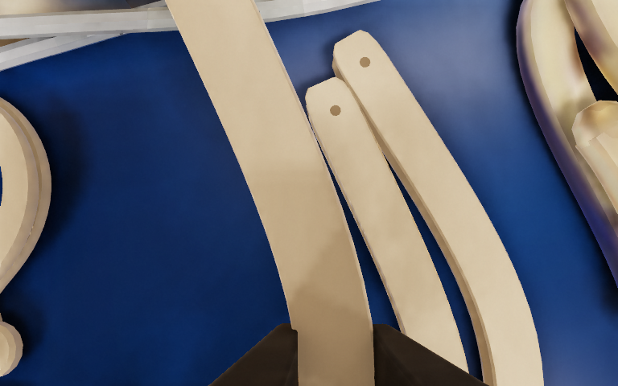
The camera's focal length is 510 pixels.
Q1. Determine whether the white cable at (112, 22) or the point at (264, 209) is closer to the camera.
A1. point at (264, 209)

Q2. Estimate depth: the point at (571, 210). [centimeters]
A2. 12.5

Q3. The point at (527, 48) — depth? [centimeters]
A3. 12.1

